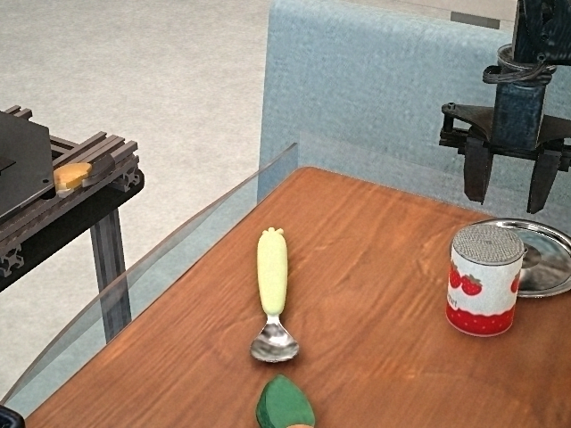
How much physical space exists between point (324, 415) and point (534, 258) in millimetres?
221

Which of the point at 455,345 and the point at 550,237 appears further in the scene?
the point at 550,237

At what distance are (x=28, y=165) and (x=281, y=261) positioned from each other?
220 millimetres

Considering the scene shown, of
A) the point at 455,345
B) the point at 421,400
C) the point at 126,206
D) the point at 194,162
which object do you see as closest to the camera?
the point at 421,400

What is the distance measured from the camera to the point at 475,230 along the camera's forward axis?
62.1 centimetres

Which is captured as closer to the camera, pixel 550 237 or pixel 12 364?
pixel 550 237

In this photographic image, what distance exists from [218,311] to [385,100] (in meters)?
0.33

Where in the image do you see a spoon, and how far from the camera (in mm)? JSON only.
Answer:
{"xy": [278, 340], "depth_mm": 620}

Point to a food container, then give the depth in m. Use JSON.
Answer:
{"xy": [482, 254], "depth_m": 0.598}

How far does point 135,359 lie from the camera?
0.61m

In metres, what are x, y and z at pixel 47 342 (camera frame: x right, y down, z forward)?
(-0.420, 0.228, 1.676)

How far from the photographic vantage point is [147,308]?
0.65m

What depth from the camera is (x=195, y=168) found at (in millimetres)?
2189

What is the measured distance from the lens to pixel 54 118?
2.41 metres

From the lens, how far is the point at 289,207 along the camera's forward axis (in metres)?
0.76

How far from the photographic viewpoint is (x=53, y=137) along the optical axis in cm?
84.6

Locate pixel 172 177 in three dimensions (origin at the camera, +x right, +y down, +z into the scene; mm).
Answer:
(-256, -82, 2153)

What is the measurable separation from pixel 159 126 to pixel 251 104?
0.25 meters

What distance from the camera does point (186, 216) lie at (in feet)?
6.62
